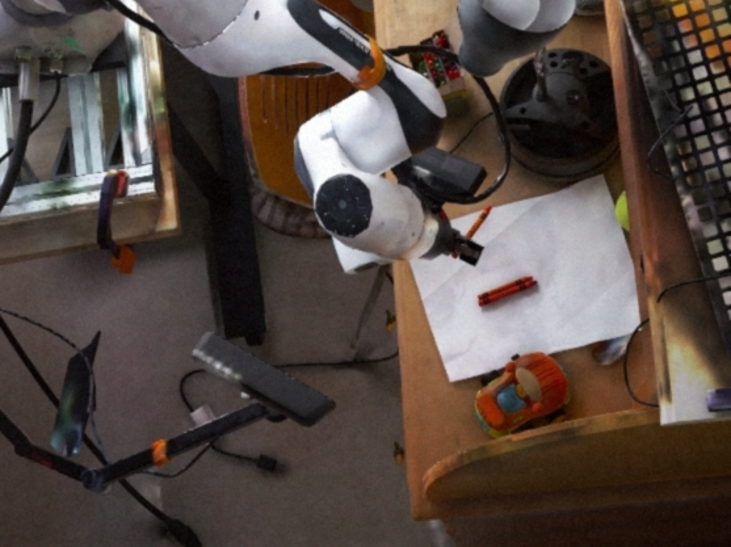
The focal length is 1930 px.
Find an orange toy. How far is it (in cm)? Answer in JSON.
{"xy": [501, 405], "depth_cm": 240.3}
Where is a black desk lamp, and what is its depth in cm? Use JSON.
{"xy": [579, 102], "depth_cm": 245.9}
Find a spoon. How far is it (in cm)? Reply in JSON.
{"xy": [600, 353], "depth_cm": 243.8}
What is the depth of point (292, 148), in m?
2.701
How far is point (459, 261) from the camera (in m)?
2.509
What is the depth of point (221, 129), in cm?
328.6
